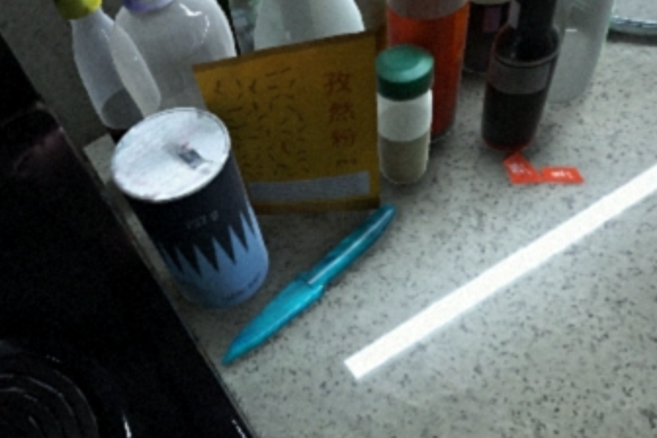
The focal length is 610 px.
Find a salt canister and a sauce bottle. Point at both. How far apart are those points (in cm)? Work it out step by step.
Salt canister: at (206, 229), depth ≈ 40.6 cm
Sauce bottle: at (425, 16), depth ≈ 42.3 cm
Difference across the image ≈ 21.4 cm
Depth difference = 42.3 − 40.6 = 1.7 cm
Total distance = √(difference across the image² + depth difference²) = √(21.4² + 1.7²) = 21.5 cm
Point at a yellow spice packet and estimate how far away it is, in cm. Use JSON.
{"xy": [306, 104], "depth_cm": 41.8}
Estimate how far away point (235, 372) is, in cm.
45.5
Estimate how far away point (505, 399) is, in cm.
40.0
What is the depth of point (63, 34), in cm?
54.3
